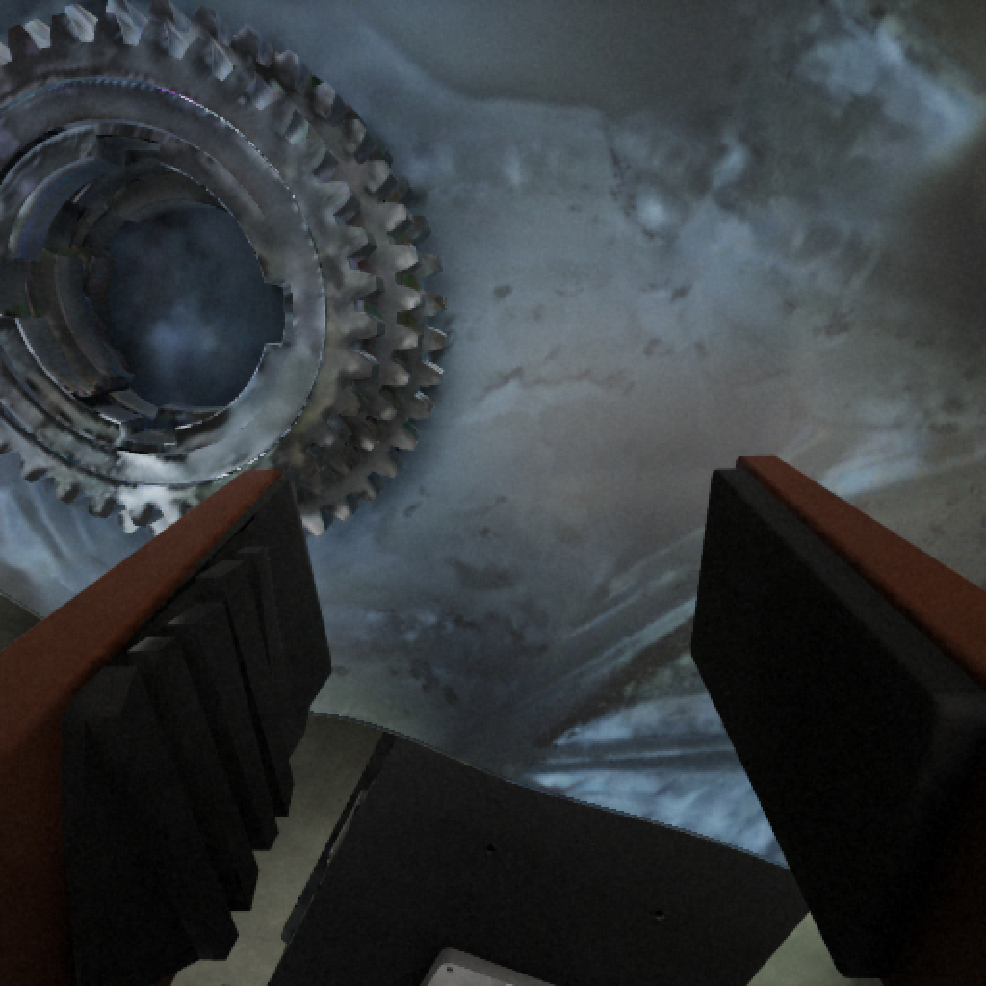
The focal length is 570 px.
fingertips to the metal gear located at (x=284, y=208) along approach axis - 5 centimeters
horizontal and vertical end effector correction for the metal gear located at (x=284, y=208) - 4 centimeters left, 4 centimeters up
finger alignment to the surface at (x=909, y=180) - 9 centimeters right, 5 centimeters up
